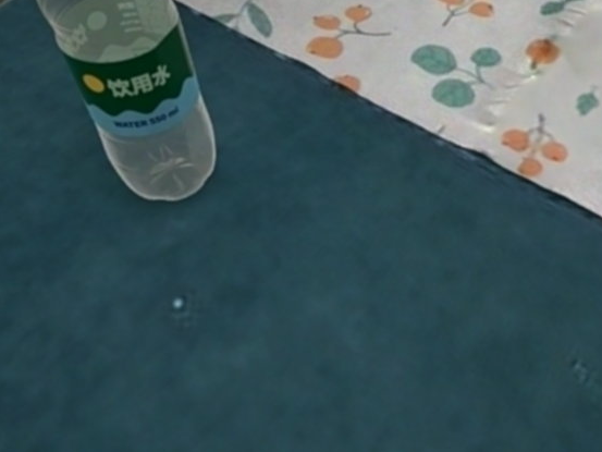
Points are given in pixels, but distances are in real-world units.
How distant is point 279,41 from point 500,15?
17.7 cm

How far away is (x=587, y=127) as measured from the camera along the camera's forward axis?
1.618 feet

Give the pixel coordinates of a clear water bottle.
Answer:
[110, 32]

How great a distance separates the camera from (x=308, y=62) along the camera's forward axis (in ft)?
1.850

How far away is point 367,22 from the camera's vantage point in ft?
1.937

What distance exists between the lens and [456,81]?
537 mm

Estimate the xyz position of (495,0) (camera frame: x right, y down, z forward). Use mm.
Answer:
(158, -184, 591)

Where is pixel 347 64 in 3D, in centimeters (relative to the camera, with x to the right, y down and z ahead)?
(3.6, -12.2, 56.2)

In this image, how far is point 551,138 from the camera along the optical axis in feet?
1.605

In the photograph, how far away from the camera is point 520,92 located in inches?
20.46

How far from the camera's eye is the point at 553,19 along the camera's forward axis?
0.568m

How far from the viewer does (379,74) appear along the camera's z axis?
55.0 centimetres
